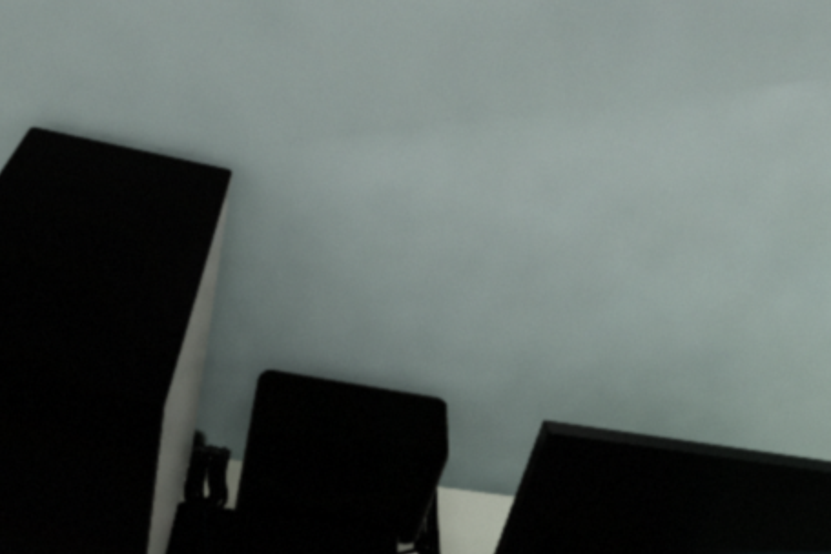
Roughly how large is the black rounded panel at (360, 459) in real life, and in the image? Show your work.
Physical size ≈ 20.1 cm
Edges: (246, 439), (442, 474)
Size in pixels = √((442 - 246)² + (474 - 439)²) = 199 px
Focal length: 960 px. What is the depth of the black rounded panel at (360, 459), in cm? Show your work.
Depth = focal length × physical size / size in pixels = 960 × 20.1 / 199 = 97.0 cm
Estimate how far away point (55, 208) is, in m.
0.745
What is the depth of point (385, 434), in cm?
97.2
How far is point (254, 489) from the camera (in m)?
0.989
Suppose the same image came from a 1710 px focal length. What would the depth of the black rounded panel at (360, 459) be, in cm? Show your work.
Depth = focal length × physical size / size in pixels = 1710 × 20.1 / 199 = 172.7 cm
